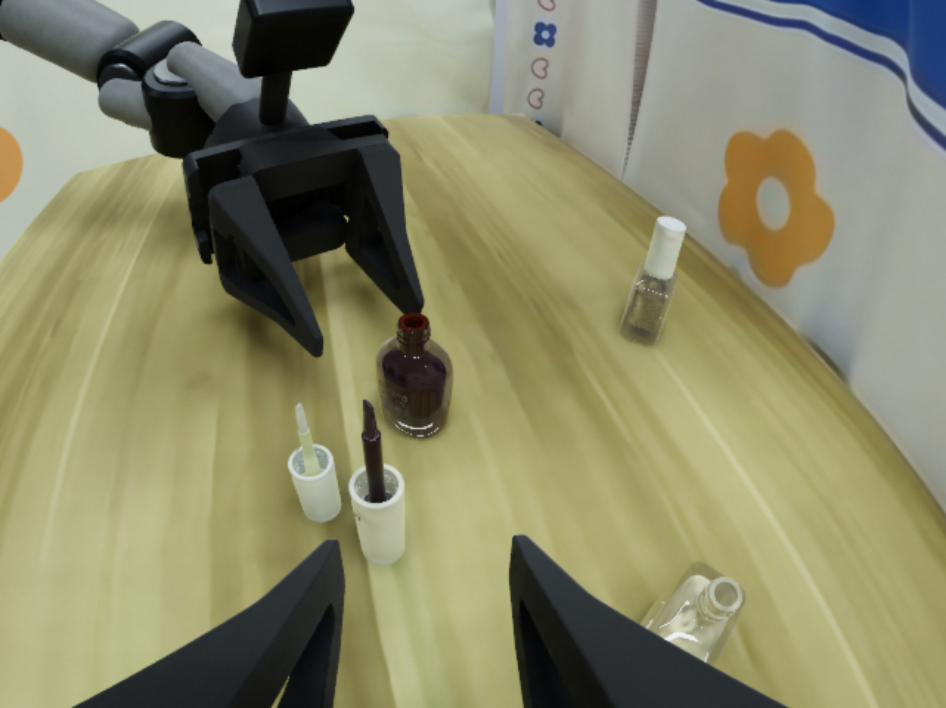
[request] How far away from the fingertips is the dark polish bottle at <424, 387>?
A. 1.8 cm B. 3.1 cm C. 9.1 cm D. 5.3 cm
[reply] C. 9.1 cm
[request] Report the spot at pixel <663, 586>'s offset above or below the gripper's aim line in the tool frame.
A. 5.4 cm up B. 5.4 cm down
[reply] B. 5.4 cm down
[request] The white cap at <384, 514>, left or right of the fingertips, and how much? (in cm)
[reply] 1.2 cm to the left
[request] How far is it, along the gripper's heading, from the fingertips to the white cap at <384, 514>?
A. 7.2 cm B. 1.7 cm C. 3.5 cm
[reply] C. 3.5 cm
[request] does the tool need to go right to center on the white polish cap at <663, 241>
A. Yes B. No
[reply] A. Yes
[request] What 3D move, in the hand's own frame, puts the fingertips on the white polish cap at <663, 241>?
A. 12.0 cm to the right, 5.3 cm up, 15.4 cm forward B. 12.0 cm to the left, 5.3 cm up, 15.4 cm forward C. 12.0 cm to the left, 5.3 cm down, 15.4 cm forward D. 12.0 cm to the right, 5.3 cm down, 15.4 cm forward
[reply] A. 12.0 cm to the right, 5.3 cm up, 15.4 cm forward
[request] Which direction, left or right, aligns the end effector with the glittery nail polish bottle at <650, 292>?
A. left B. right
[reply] B. right
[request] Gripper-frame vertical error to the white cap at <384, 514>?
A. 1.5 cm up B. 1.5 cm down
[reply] B. 1.5 cm down
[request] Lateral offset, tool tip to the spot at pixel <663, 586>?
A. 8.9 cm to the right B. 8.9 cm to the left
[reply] A. 8.9 cm to the right
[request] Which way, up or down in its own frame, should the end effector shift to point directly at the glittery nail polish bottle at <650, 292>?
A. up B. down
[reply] A. up
